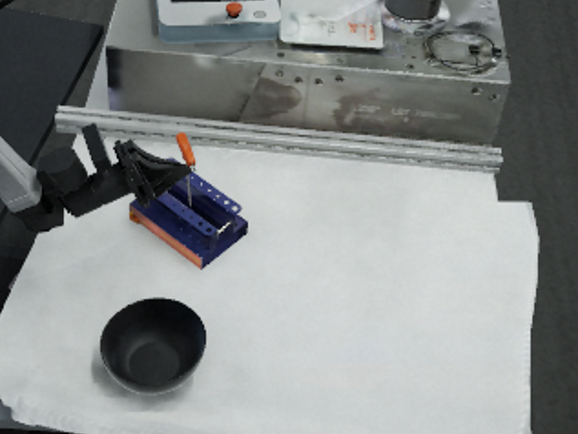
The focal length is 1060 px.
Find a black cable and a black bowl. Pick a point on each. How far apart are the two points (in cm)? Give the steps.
Black cable: at (474, 48), depth ≈ 209.2 cm
Black bowl: at (166, 329), depth ≈ 178.2 cm
Gap across the image ≈ 75.8 cm
Depth gap = 209.2 - 178.2 = 31.0 cm
Straight-line distance = √(gap across the image² + depth gap²) = √(75.8² + 31.0²) = 81.9 cm
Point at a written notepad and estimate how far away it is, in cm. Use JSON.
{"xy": [309, 8], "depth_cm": 211.0}
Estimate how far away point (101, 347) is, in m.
1.688
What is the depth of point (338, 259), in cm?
194.2
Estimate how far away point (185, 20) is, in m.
2.014
